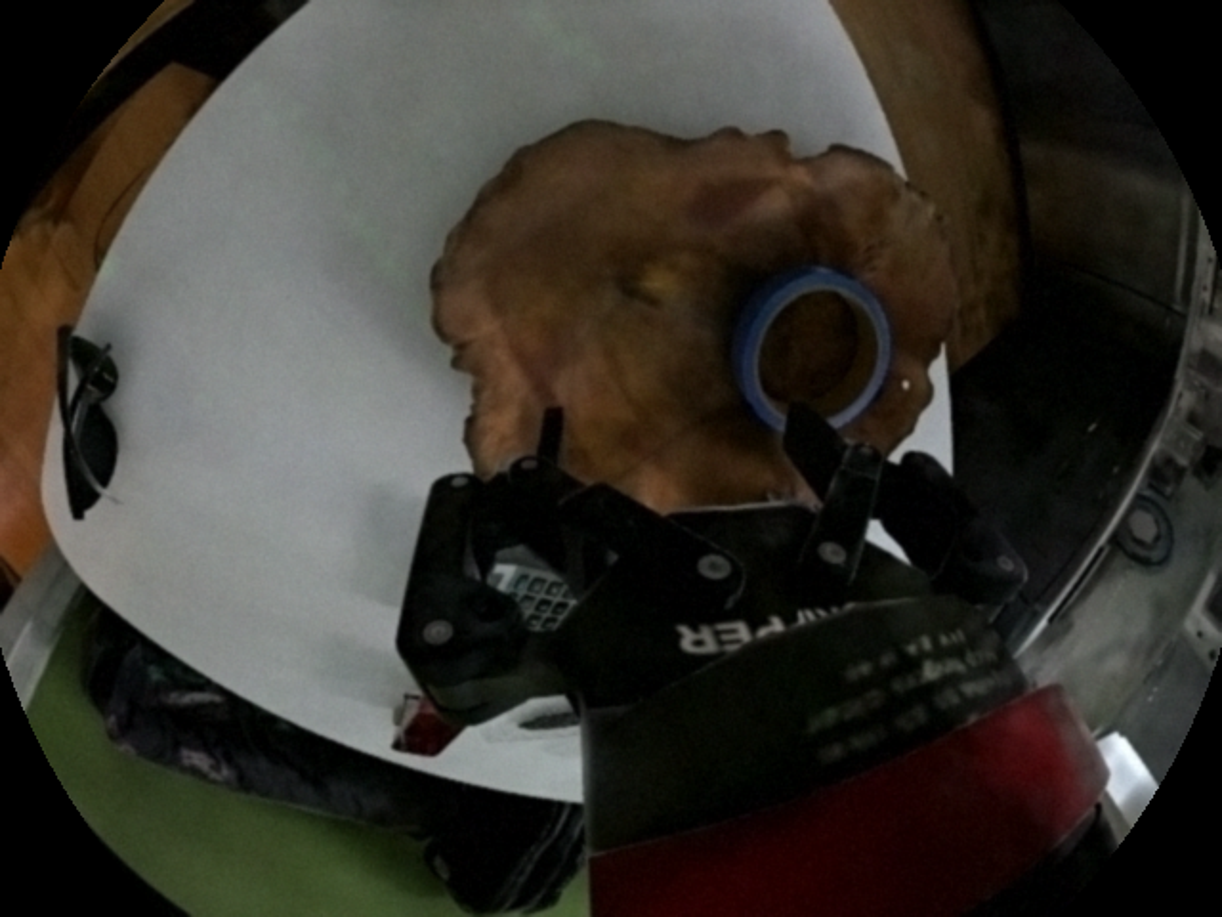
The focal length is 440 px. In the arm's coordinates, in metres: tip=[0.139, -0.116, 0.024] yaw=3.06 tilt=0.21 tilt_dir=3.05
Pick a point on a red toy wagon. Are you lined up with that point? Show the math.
Red toy wagon: at (411, 730)
Spot straight below the gripper: (627, 361)
Offset right in the image ≈ -0.216 m
Offset up in the image ≈ -0.328 m
Image right, in the arm's axes = (cos(yaw), sin(yaw)) = (cos(3.06), sin(3.06)) = (-0.997, 0.082)
Image up, in the arm's axes = (-sin(yaw), cos(yaw)) = (-0.082, -0.997)
Move = offset right × image right + offset up × image up = -0.216 × (-0.997, 0.082) + (-0.328) × (-0.082, -0.997) = (0.242, 0.309) m
New position = tip + move = (0.139, -0.116) + (0.242, 0.309) = (0.381, 0.193) m
Length of the move = √(0.242² + 0.309²) = 0.392 m
Lined up (within 0.02 m)? 0.392 ≥ 0.02, so no
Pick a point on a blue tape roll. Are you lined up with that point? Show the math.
Blue tape roll: at (768, 293)
Spot straight below the gripper: (627, 361)
Offset right in the image ≈ 0.072 m
Offset up in the image ≈ 0.038 m
Image right, in the arm's axes = (cos(yaw), sin(yaw)) = (cos(3.06), sin(3.06)) = (-0.997, 0.082)
Image up, in the arm's axes = (-sin(yaw), cos(yaw)) = (-0.082, -0.997)
Move = offset right × image right + offset up × image up = 0.072 × (-0.997, 0.082) + 0.038 × (-0.082, -0.997) = (-0.075, -0.032) m
New position = tip + move = (0.139, -0.116) + (-0.075, -0.032) = (0.064, -0.148) m
Length of the move = √((-0.075)² + (-0.032)²) = 0.082 m
Lined up (within 0.02 m)? 0.082 ≥ 0.02, so no
